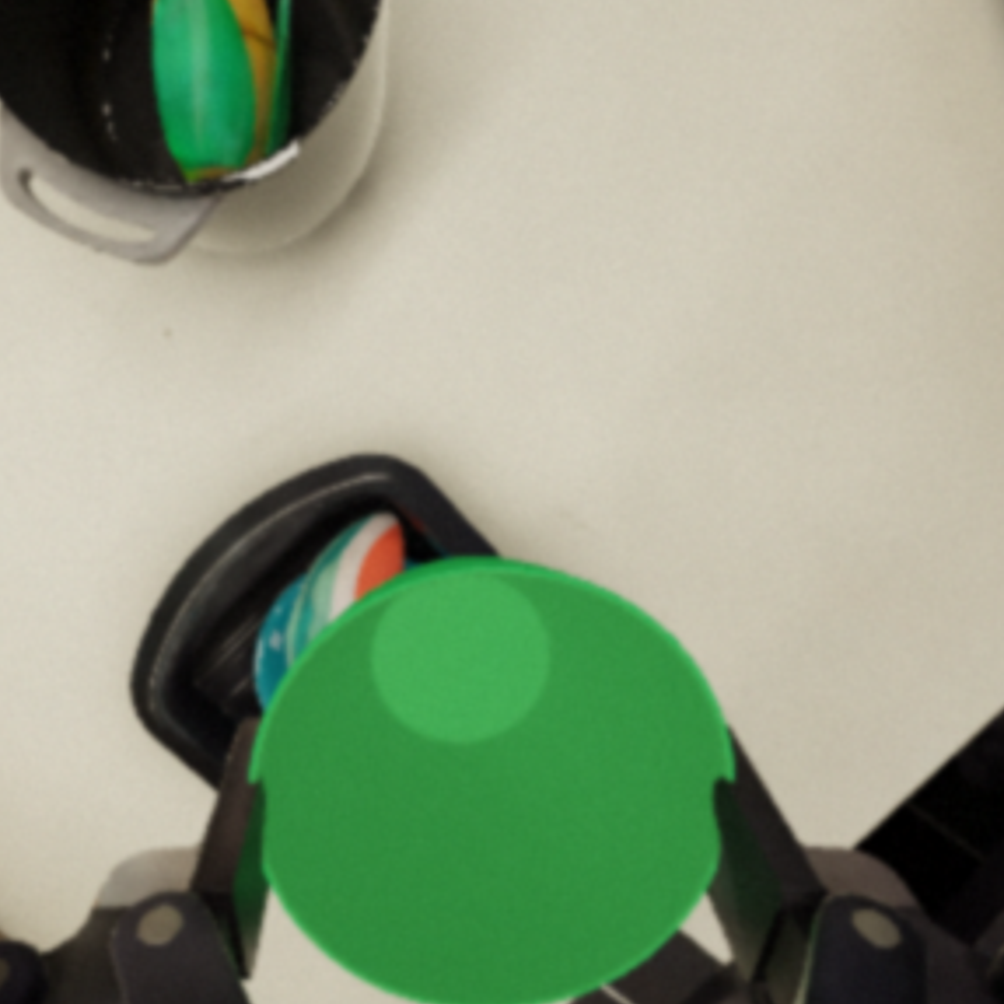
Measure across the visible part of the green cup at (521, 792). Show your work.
True size ~ 7.8 cm
Edge pixels: (255, 739), (716, 831)
Apparent size = sqrt((716 - 255)**2 + (831 - 739)**2) = 470 px
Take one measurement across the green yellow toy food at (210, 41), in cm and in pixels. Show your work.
True size ~ 4.2 cm
Edge pixels: (154, 41), (289, 41)
Apparent size = 289 - 154 = 135 px
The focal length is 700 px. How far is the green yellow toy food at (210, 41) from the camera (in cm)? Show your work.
Distance = focal length * true size / apparent size = 700 * 4.2 / 135 = 21.8 cm
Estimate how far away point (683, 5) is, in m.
0.26
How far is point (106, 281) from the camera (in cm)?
26.8
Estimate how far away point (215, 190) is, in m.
0.18
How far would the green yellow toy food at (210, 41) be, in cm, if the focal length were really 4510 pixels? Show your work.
Distance = focal length * true size / apparent size = 4510 * 4.2 / 135 = 140.3 cm
